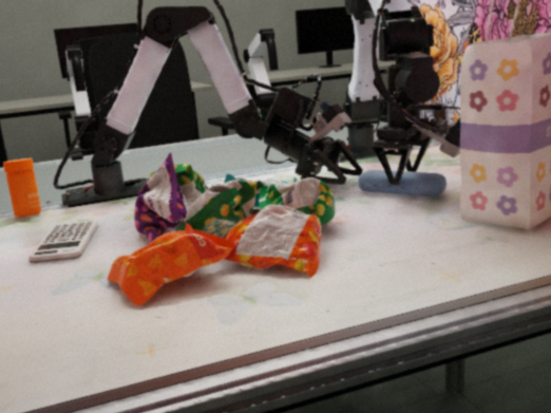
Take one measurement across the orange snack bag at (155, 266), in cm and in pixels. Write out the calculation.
True size ≈ 14.6 cm
Edges: (120, 286), (214, 234)
Size in pixels = sqrt((214 - 120)^2 + (286 - 234)^2) = 107 px
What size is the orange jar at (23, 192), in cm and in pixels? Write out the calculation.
True size ≈ 8.7 cm
Edges: (19, 171), (28, 215)
Size in pixels = sqrt((28 - 19)^2 + (215 - 171)^2) = 45 px
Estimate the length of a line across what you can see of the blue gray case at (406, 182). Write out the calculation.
True size ≈ 16.1 cm
Edges: (358, 180), (446, 185)
Size in pixels = sqrt((446 - 358)^2 + (185 - 180)^2) = 88 px
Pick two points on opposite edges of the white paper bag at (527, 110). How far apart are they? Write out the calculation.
True size ≈ 27.2 cm
Edges: (527, 35), (527, 229)
Size in pixels = 229 - 35 = 194 px
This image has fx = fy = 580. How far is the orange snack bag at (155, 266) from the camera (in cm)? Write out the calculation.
Depth = focal length * true size / size in pixels = 580 * 14.6 / 107 = 79.1 cm
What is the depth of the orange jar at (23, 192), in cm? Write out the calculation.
Depth = focal length * true size / size in pixels = 580 * 8.7 / 45 = 112.1 cm
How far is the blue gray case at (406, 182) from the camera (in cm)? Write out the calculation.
Depth = focal length * true size / size in pixels = 580 * 16.1 / 88 = 106.1 cm
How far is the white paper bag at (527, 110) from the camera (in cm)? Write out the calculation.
Depth = focal length * true size / size in pixels = 580 * 27.2 / 194 = 81.3 cm
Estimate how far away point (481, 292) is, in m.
0.68
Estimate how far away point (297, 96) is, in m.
1.16
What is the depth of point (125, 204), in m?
1.17
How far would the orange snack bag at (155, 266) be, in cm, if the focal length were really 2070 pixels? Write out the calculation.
Depth = focal length * true size / size in pixels = 2070 * 14.6 / 107 = 282.4 cm
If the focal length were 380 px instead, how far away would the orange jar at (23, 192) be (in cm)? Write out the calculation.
Depth = focal length * true size / size in pixels = 380 * 8.7 / 45 = 73.5 cm
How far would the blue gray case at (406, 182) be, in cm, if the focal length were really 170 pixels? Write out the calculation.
Depth = focal length * true size / size in pixels = 170 * 16.1 / 88 = 31.1 cm
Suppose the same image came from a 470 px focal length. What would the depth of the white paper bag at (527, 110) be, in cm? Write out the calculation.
Depth = focal length * true size / size in pixels = 470 * 27.2 / 194 = 65.9 cm
